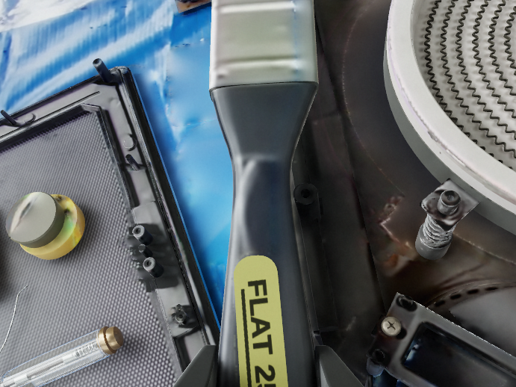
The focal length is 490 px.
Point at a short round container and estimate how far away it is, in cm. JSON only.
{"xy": [36, 223], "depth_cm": 27.5}
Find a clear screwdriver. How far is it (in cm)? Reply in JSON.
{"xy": [53, 361], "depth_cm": 24.2}
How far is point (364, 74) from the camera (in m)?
0.295
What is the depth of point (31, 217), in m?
0.278
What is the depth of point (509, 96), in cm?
21.6
